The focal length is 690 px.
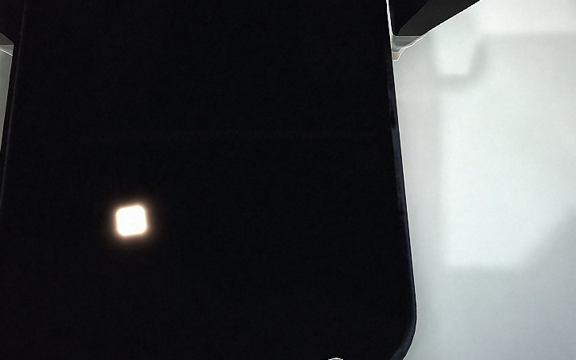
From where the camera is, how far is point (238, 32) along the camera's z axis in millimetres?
151

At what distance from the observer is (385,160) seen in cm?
14.0

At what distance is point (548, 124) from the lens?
0.575 ft

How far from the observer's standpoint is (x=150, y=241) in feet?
0.44

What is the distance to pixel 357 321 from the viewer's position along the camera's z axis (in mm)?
129

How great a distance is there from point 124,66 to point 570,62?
0.12 meters

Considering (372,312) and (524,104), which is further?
(524,104)

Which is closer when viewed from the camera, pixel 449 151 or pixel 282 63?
pixel 282 63

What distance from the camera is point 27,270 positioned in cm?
13.1

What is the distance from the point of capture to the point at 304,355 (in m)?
0.13

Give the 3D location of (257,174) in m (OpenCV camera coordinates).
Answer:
(-0.006, -0.001, 0.139)

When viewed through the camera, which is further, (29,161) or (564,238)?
(564,238)

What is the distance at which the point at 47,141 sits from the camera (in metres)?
0.14

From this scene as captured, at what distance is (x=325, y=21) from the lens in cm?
15.2

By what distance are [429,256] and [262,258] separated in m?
0.05

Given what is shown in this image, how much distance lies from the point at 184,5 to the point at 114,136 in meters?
0.04

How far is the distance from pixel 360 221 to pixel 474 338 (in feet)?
0.15

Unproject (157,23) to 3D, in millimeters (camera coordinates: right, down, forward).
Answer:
(-29, -35, 151)

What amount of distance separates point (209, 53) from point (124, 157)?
0.096ft

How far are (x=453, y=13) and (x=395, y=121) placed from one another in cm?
2.4

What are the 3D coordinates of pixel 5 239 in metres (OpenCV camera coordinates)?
(-0.055, 0.011, 0.133)
